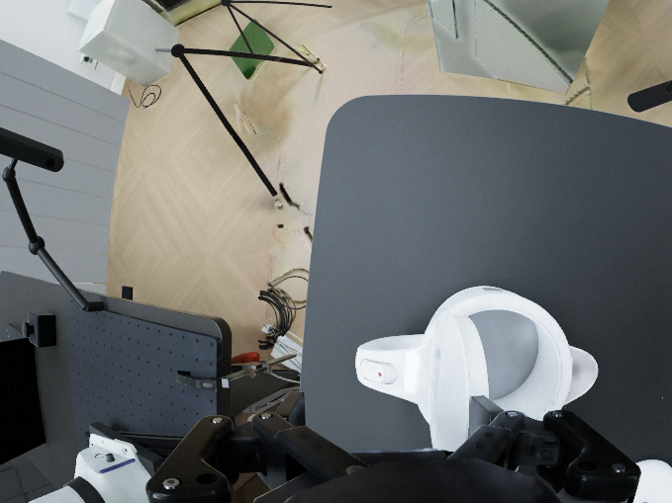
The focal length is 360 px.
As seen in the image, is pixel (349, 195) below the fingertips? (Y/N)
N.
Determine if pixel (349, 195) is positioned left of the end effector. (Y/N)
Y
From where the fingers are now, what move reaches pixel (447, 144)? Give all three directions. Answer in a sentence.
Shift 3.5 in right, 9.0 in up and 8.8 in forward.
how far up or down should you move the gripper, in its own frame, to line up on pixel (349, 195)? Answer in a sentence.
Pixel (349, 195) is 6.7 in up.
